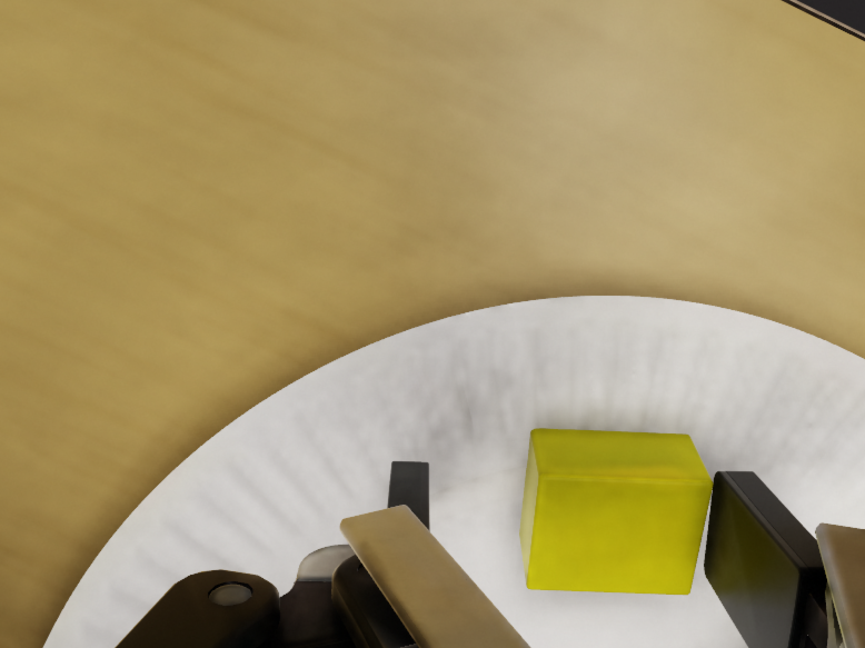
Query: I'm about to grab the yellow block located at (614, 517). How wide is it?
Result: 3.4 cm
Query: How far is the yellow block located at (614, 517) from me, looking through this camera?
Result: 16.3 cm
